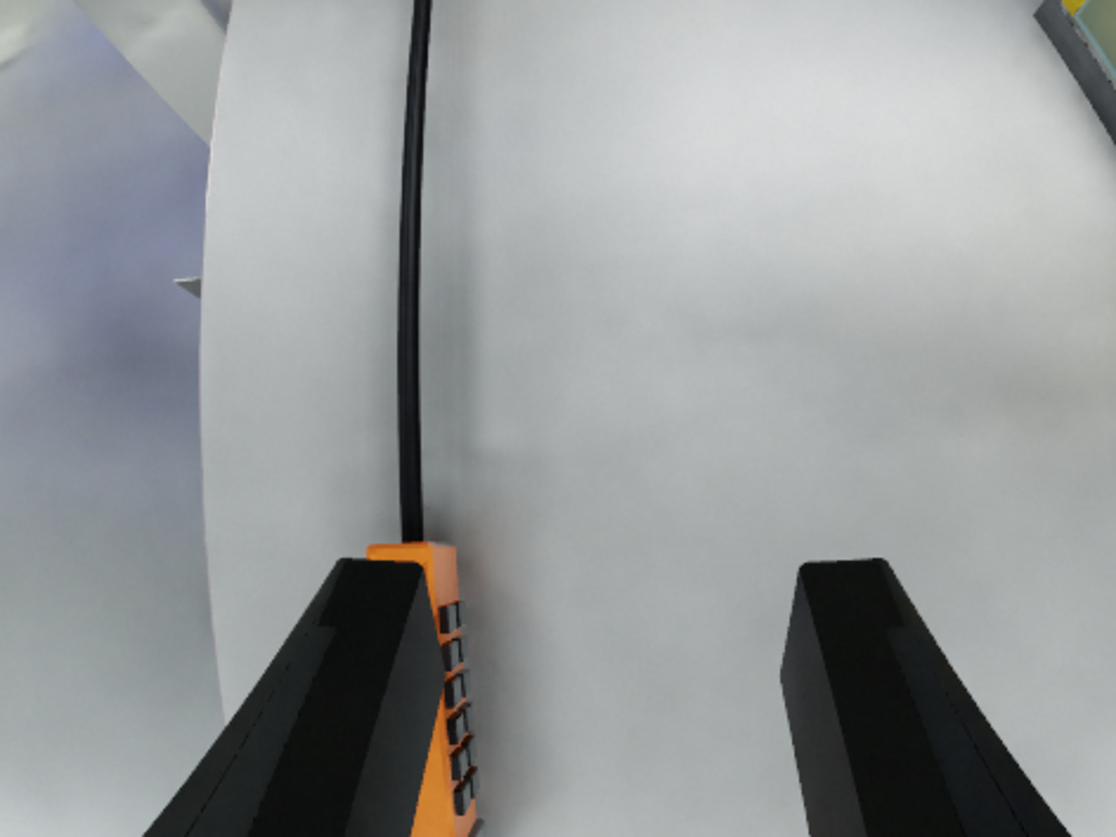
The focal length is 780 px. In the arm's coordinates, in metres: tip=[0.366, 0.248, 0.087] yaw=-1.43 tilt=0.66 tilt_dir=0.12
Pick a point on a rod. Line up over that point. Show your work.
Rod: pixel (440, 814)
Spot straight below the gripper: (613, 587)
Gap right in the picture ≈ -0.034 m
Gap up in the picture ≈ -0.046 m
Picture right, in the arm's axes = (cos(yaw), sin(yaw)) = (cos(-1.43), sin(-1.43)) = (0.140, -0.990)
Picture up, in the arm's axes = (-sin(yaw), cos(yaw)) = (0.990, 0.140)
Move = gap right × picture right + gap up × picture up = -0.034 × (0.140, -0.990) + (-0.046) × (0.990, 0.140) = (-0.050, 0.027) m
Target = tip + move = (0.366, 0.248) + (-0.050, 0.027) = (0.316, 0.275) m
Distance to move = √((-0.050)² + 0.027²) = 0.057 m
Lined up before the move (within 0.02 m)? 0.057 ≥ 0.02, so no
